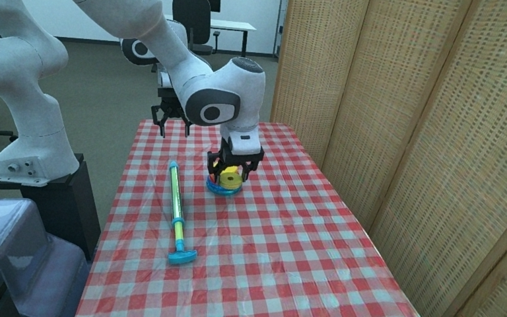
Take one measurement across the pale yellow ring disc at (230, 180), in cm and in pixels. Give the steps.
Actual span ≈ 6.2 cm
Edges: (219, 180), (242, 180)
Span in the image = 242 − 219 = 23 px
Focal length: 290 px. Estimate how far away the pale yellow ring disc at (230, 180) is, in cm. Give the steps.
Distance = focal length × actual span ÷ span in the image = 290 × 6.2 ÷ 23 = 78.2 cm
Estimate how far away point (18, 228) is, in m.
0.700
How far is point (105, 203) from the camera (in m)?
1.836
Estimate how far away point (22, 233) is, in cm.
71.3
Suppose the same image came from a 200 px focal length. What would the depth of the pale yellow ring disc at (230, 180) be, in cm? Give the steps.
Distance = focal length × actual span ÷ span in the image = 200 × 6.2 ÷ 23 = 53.9 cm
